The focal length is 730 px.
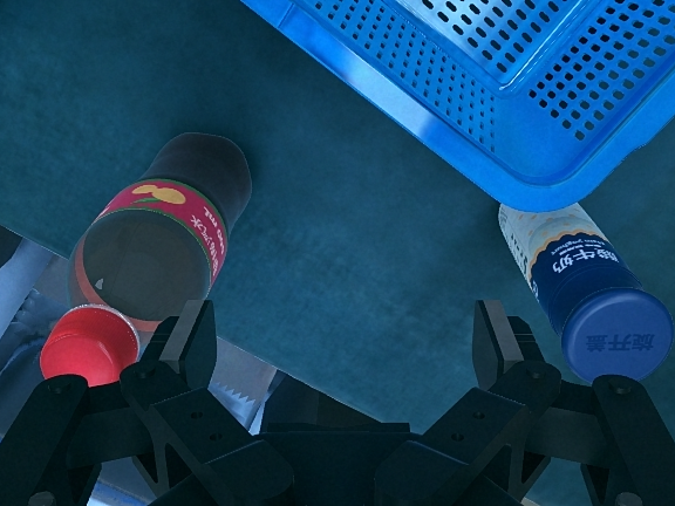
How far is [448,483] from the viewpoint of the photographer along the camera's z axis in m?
0.13

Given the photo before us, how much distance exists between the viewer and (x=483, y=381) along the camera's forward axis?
203 mm

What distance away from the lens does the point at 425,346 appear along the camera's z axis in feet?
1.74

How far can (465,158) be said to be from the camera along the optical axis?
36.8 centimetres

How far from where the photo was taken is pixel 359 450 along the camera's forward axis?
151 millimetres

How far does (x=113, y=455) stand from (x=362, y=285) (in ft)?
1.13

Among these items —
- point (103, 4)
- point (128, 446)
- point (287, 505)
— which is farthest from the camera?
point (103, 4)

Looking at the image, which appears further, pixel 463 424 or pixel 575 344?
pixel 575 344

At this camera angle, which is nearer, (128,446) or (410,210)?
(128,446)

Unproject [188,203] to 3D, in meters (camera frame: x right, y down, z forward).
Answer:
(-0.071, -0.024, 0.349)

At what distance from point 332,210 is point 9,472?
1.179ft

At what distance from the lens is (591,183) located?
14.65 inches

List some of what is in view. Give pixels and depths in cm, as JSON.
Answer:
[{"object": "soda bottle", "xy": [204, 183], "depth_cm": 38.4}, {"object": "blue basket", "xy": [523, 145], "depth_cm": 40.5}]

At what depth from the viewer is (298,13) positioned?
0.34 m

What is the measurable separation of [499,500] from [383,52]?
279 millimetres

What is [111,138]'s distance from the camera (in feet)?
1.56

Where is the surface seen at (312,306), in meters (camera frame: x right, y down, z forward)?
(-0.018, 0.038, 0.520)

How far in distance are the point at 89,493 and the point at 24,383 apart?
0.49 m
